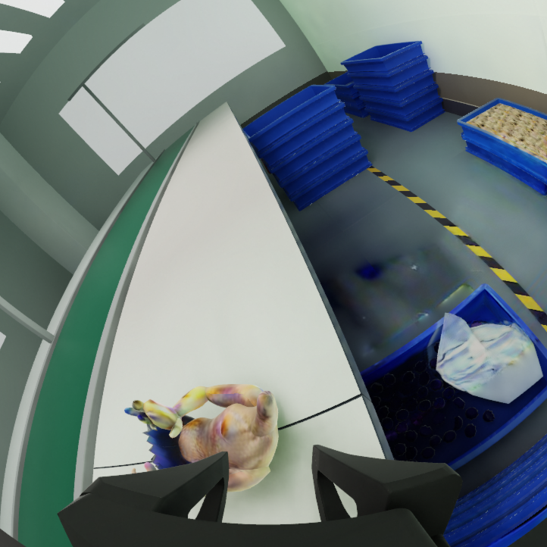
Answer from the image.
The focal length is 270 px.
(1) What depth would a depth sensor at the camera report for the blue crate seen at [477, 298]? Tell me briefly.
Solution: 75.0 cm.
(2) Determine whether point [355, 146] or point [333, 494] is closer to the camera. Answer in a sentence.
Solution: Point [333, 494] is closer.
(3) How far apart are the blue crate seen at [477, 298] and the white plastic bag seen at [482, 372] in real space, point to point? Tell me briefly.
Solution: Roughly 26.6 cm in a straight line.
(4) Is the stacked tray seen at [461, 507] further back in the scene than the white plastic bag seen at [482, 372]? (yes/no)
Solution: No.
(5) Under 100 cm from the camera, point [491, 329]? (yes/no)
Solution: Yes.
(6) What is the direct line distance between point [204, 420] and the stacked tray seen at [461, 507]? Answer in a sentence.
Solution: It's about 75.8 cm.
(7) Distance of point [204, 420] from the lens? Tell me briefly.
Solution: Approximately 17.8 cm.
(8) Verify: point [289, 162] has smaller depth from the camera than point [107, 329]. (yes/no)
Solution: No.
